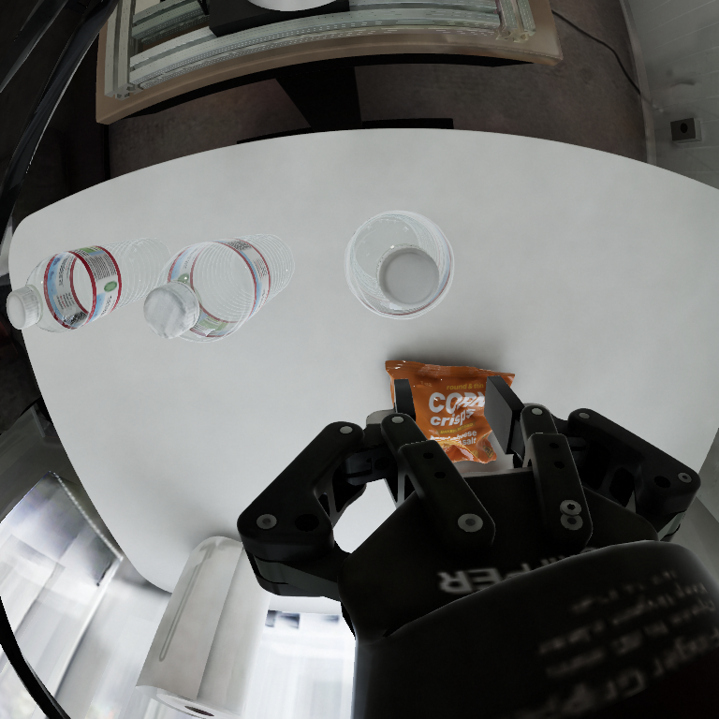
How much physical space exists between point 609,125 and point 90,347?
5.071ft

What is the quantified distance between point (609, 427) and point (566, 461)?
38 mm

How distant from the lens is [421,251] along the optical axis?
5.84 inches

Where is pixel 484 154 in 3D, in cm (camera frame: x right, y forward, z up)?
(12.3, 29.4, 20.3)

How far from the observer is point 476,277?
0.343 meters

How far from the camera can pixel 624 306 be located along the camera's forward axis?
1.133 ft

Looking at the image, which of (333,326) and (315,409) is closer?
(333,326)

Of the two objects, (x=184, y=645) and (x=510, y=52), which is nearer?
(x=510, y=52)

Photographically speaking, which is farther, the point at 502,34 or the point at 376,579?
the point at 502,34

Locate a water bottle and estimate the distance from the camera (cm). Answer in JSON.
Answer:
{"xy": [211, 269], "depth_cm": 18.0}

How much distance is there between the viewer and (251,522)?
0.254ft

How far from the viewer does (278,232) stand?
1.086 feet

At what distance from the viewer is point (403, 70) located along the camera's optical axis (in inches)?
32.42

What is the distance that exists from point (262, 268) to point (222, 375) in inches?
7.94

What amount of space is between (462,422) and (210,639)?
0.417 m

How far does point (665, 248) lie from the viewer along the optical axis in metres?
0.313

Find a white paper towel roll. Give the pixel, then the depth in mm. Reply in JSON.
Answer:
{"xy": [198, 658], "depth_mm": 291}

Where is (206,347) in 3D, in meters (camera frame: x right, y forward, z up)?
(-0.175, 0.379, 0.013)

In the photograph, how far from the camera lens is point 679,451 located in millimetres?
432
